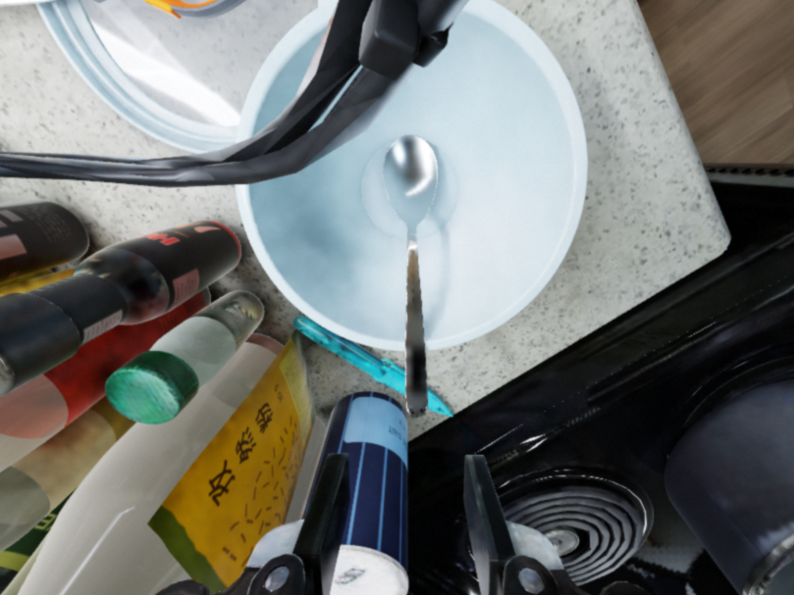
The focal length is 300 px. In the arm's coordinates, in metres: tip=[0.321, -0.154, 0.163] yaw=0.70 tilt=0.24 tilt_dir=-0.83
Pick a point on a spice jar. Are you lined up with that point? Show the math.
Spice jar: at (234, 325)
Where the gripper would land: (406, 348)
Error right in the picture ≈ -0.129 m
Error up in the picture ≈ -0.003 m
Picture right, in the arm's axes = (cos(yaw), sin(yaw)) = (cos(0.70), sin(0.70)) = (0.765, 0.644)
Picture up, in the arm's axes = (-sin(yaw), cos(yaw)) = (-0.644, 0.765)
Move = error right × picture right + error up × picture up = -0.129 × (0.765, 0.644) + (-0.003) × (-0.644, 0.765) = (-0.097, -0.085) m
Goal = tip + move = (0.321, -0.154) + (-0.097, -0.085) = (0.224, -0.239) m
Length of the move = √((-0.097)² + (-0.085)²) = 0.129 m
Lined up (within 0.02 m)? 0.129 ≥ 0.02, so no
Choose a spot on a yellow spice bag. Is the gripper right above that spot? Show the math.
Yellow spice bag: at (217, 524)
Where the gripper would land: (406, 348)
Error right in the picture ≈ -0.103 m
Error up in the picture ≈ -0.071 m
Picture right, in the arm's axes = (cos(yaw), sin(yaw)) = (cos(0.70), sin(0.70)) = (0.765, 0.644)
Picture up, in the arm's axes = (-sin(yaw), cos(yaw)) = (-0.644, 0.765)
Move = error right × picture right + error up × picture up = -0.103 × (0.765, 0.644) + (-0.071) × (-0.644, 0.765) = (-0.033, -0.121) m
Goal = tip + move = (0.321, -0.154) + (-0.033, -0.121) = (0.288, -0.275) m
Length of the move = √((-0.033)² + (-0.121)²) = 0.125 m
Lined up (within 0.02 m)? 0.125 ≥ 0.02, so no
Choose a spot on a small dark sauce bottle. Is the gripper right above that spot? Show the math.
Small dark sauce bottle: at (129, 272)
Where the gripper would land: (406, 348)
Error right in the picture ≈ -0.143 m
Error up in the picture ≈ 0.058 m
Picture right, in the arm's axes = (cos(yaw), sin(yaw)) = (cos(0.70), sin(0.70)) = (0.765, 0.644)
Picture up, in the arm's axes = (-sin(yaw), cos(yaw)) = (-0.644, 0.765)
Move = error right × picture right + error up × picture up = -0.143 × (0.765, 0.644) + 0.058 × (-0.644, 0.765) = (-0.147, -0.048) m
Goal = tip + move = (0.321, -0.154) + (-0.147, -0.048) = (0.174, -0.202) m
Length of the move = √((-0.147)² + (-0.048)²) = 0.155 m
Lined up (within 0.02 m)? 0.155 ≥ 0.02, so no
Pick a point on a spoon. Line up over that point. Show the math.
Spoon: at (411, 152)
Where the gripper would land: (406, 348)
Error right in the picture ≈ 0.004 m
Error up in the picture ≈ 0.117 m
Picture right, in the arm's axes = (cos(yaw), sin(yaw)) = (cos(0.70), sin(0.70)) = (0.765, 0.644)
Picture up, in the arm's axes = (-sin(yaw), cos(yaw)) = (-0.644, 0.765)
Move = error right × picture right + error up × picture up = 0.004 × (0.765, 0.644) + 0.117 × (-0.644, 0.765) = (-0.072, 0.092) m
Goal = tip + move = (0.321, -0.154) + (-0.072, 0.092) = (0.249, -0.062) m
Length of the move = √((-0.072)² + 0.092²) = 0.117 m
Lined up to begin with (within 0.02 m)? 0.117 ≥ 0.02, so no
